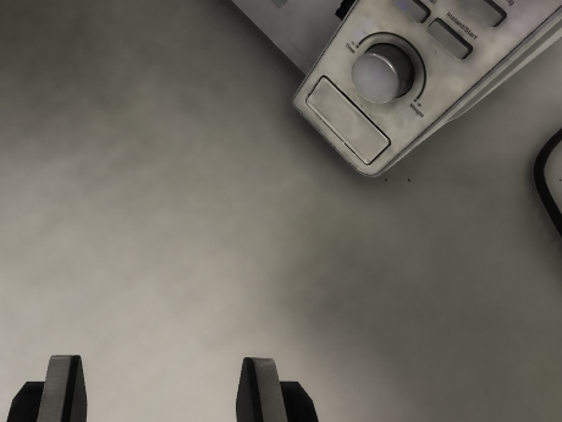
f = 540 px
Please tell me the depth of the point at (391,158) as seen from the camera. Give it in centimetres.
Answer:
35.1 centimetres.
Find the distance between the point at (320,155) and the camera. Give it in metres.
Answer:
0.389 metres.
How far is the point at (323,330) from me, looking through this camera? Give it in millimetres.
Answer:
331 millimetres.
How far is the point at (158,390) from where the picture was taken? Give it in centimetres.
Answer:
27.9 centimetres.
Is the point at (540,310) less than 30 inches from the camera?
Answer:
Yes.
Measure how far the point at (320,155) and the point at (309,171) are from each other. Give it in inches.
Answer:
0.7 inches.
